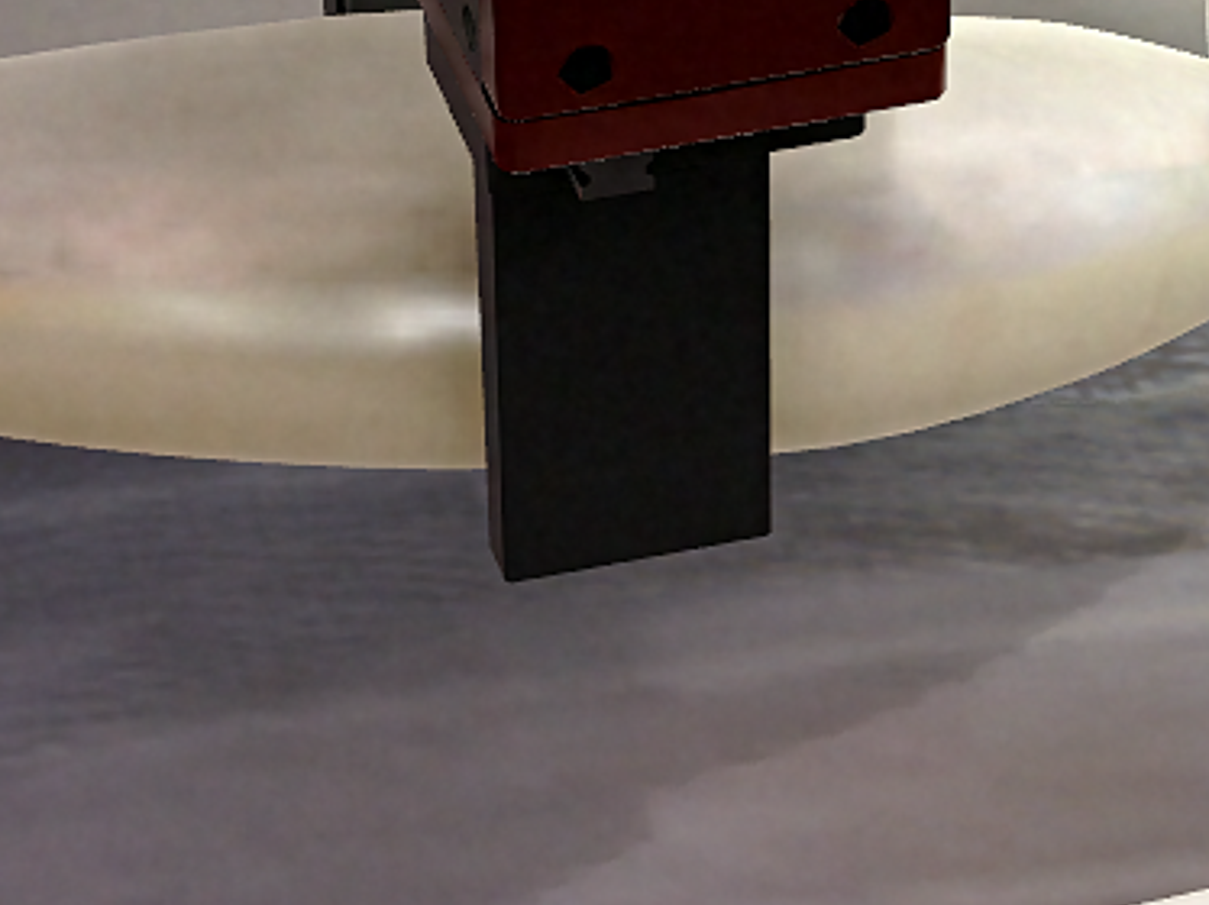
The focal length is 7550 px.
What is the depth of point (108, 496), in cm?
83.6
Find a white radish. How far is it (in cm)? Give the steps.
Location: (143, 318)
Edges: (78, 45), (95, 448)
Span in the image = sqrt((95 - 78)^2 + (448 - 45)^2) = 403 px
Real span ≈ 4.1 cm
Distance = focal length * real span / span in the image = 7550 * 4.1 / 403 = 76.8 cm
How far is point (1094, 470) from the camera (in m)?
0.846
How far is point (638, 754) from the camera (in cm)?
79.9
